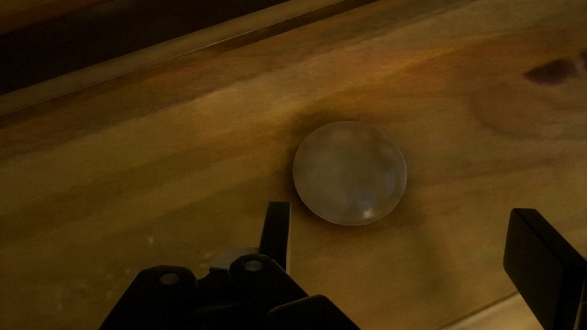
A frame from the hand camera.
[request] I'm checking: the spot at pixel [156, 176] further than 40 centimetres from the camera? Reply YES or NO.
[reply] NO.
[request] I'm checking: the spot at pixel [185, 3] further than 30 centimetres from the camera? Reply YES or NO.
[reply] YES.
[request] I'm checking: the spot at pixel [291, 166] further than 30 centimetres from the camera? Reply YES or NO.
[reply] NO.
